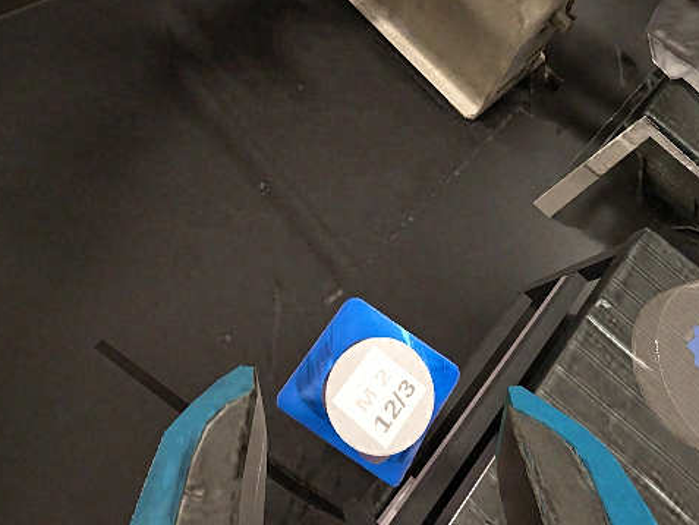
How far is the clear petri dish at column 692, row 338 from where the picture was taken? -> approximately 21.3 centimetres
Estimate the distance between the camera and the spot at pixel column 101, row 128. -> approximately 38.1 centimetres
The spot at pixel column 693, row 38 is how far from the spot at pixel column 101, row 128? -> approximately 47.8 centimetres
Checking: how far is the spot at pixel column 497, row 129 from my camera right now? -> approximately 42.7 centimetres
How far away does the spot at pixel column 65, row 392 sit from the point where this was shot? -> approximately 32.1 centimetres
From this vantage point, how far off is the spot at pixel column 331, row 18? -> approximately 44.4 centimetres
